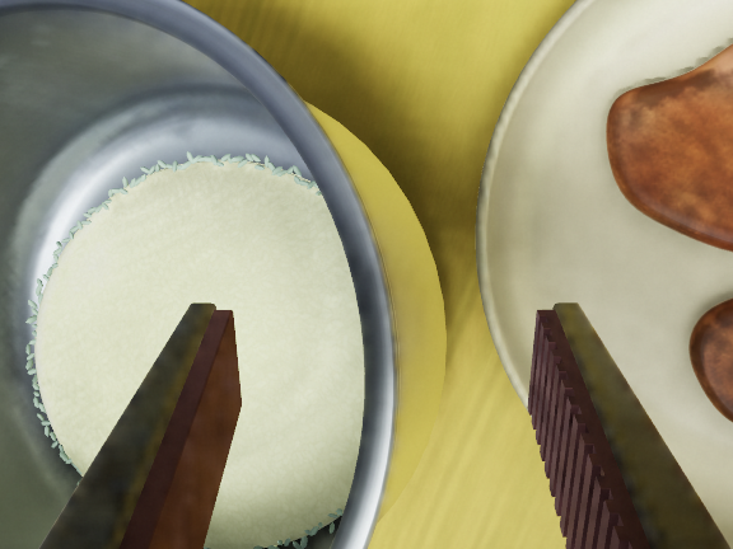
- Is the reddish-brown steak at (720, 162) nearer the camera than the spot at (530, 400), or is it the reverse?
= spot at (530, 400)
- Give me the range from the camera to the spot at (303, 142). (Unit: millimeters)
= 188
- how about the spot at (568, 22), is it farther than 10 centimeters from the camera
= Yep.
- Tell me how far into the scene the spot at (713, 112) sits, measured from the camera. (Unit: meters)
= 0.255
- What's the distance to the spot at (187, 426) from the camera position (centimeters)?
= 10.3
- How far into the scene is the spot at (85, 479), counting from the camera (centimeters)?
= 9.3
